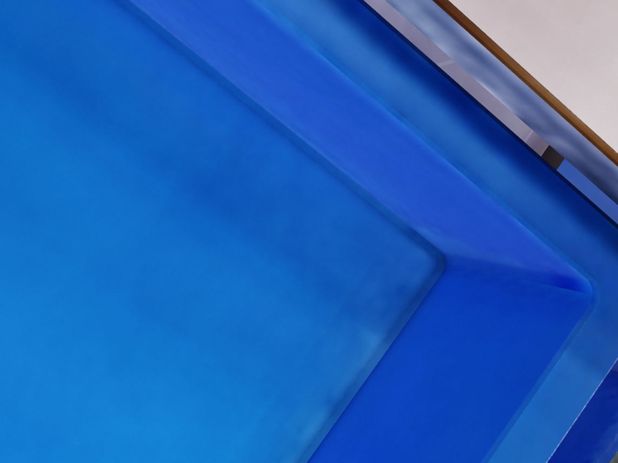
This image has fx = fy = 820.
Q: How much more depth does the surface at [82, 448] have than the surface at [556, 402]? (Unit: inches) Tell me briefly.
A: Approximately 1.6 in.
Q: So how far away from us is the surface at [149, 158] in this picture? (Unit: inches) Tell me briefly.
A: Looks like 9.5 in.
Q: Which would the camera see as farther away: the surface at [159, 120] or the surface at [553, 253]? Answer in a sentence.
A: That's the surface at [159, 120].
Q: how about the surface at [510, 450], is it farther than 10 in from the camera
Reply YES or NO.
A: NO
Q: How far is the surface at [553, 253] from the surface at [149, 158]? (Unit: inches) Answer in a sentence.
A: It comes to 4.6 in.
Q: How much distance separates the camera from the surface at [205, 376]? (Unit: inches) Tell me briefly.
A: 9.9 in from the camera.
